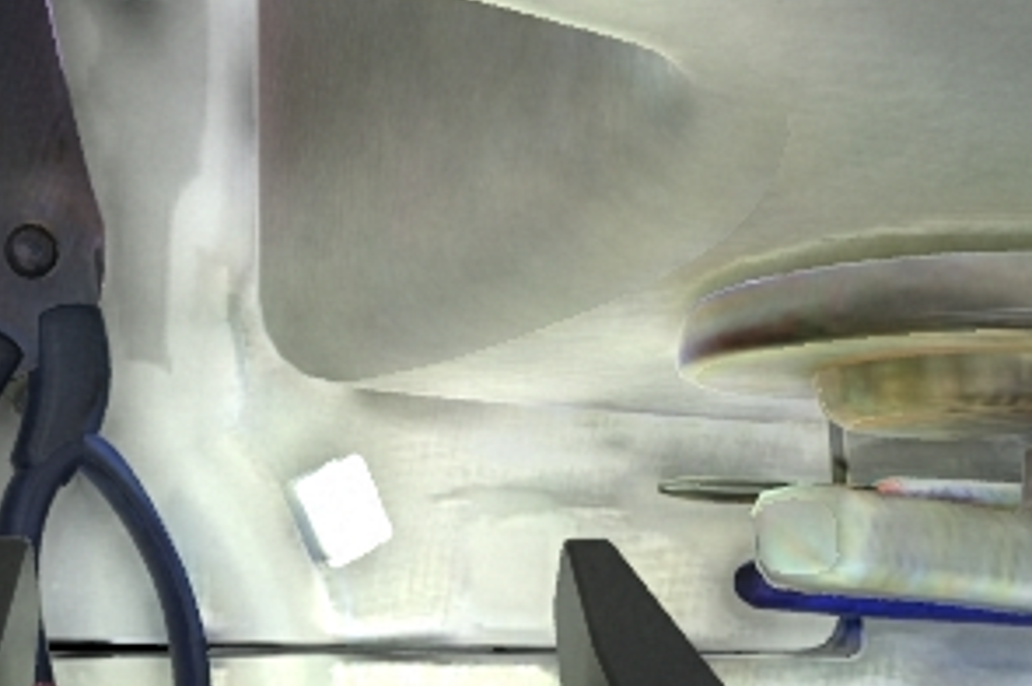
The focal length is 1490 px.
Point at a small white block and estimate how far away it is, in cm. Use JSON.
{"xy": [348, 502], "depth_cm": 26.6}
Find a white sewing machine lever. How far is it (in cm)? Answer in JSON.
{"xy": [1009, 561], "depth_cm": 23.8}
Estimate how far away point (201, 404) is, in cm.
26.7
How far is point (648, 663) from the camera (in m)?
0.116
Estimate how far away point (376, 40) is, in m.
0.246
